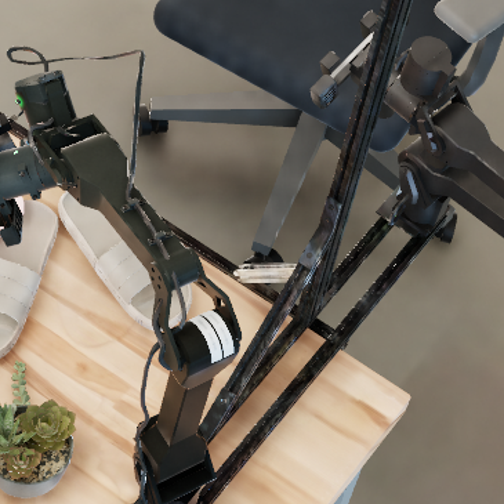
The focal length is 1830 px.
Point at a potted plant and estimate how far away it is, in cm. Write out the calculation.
Pixel: (13, 461)
Edges: (16, 496), (22, 404)
Size in the image = sqrt((22 - 16)^2 + (496 - 404)^2) = 92 px
Physical size ≈ 11.7 cm
Distance from the camera = focal length * physical size / size in the image = 1830 * 11.7 / 92 = 232.7 cm
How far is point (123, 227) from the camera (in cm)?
201.7
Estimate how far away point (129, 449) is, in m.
2.371
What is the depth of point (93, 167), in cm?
204.9
